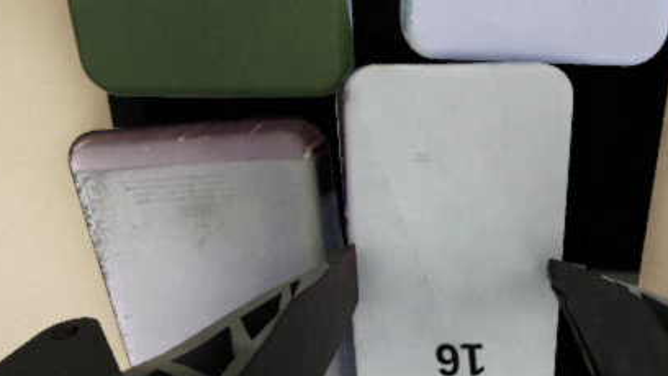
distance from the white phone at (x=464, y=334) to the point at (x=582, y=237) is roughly 1.8 inches
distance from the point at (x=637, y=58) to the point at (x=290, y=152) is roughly 3.6 inches
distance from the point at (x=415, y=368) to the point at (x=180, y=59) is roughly 4.1 inches
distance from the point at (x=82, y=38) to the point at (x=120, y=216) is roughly 1.8 inches
